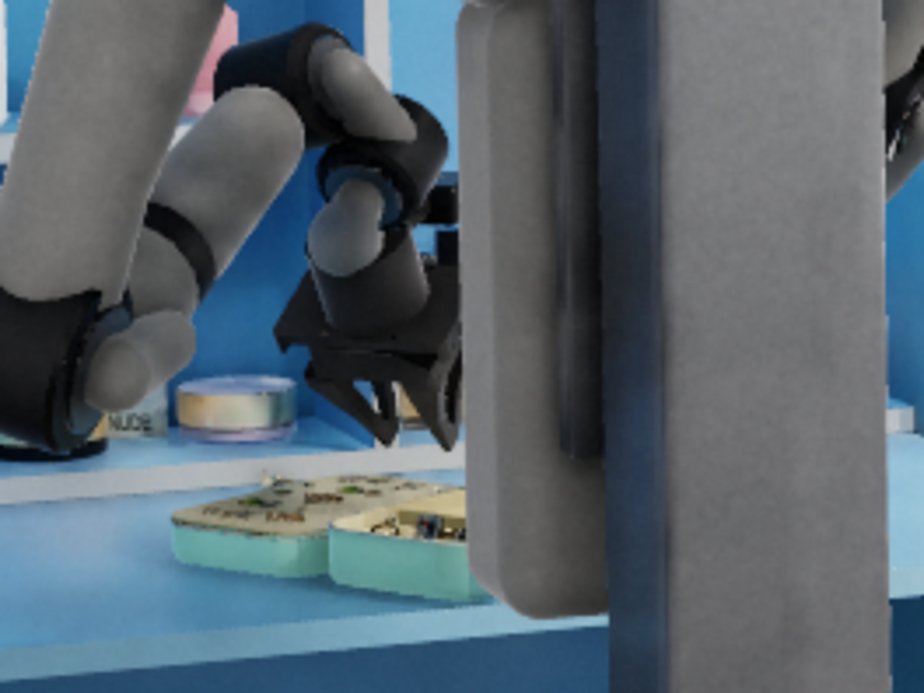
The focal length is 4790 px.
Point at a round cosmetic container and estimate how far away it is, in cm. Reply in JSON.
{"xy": [211, 397], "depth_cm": 286.4}
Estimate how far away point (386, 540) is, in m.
2.503
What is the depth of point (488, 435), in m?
2.199
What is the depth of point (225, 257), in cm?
237.5
